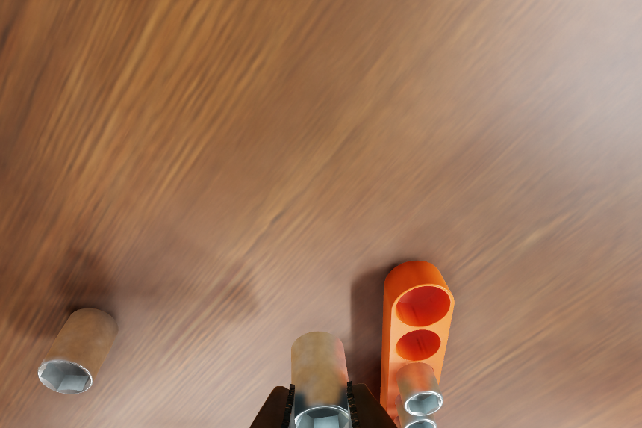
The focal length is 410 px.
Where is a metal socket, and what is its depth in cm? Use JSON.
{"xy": [83, 330], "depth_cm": 12.3}
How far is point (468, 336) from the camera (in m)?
0.145
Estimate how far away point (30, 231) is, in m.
0.117
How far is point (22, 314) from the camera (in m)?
0.132
